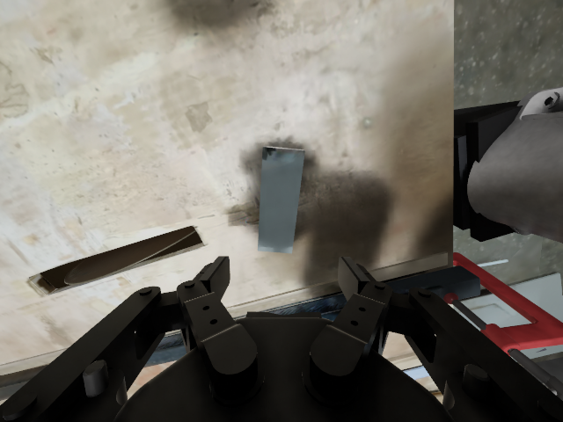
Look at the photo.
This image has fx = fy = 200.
Query: distance from camera to the blue-grey block at pixel (289, 167)? (in m)
Result: 0.240 m.
Query: Where along the depth axis is pixel (432, 267), counting from the camera? (in m)
Result: 0.312 m.
Query: Could you estimate how far pixel (503, 342) is from the camera? (in m)
Result: 0.223 m.
Query: Find the real distance, not the image one, between pixel (224, 312) and the blue-grey block at pixel (289, 167). (in m)
Result: 0.194 m.
Query: Of the two, pixel (238, 307) and pixel (261, 334), which one is farther back?
Result: Pixel (238, 307).
Query: Estimate depth: pixel (342, 274). (in m)
Result: 0.134 m.
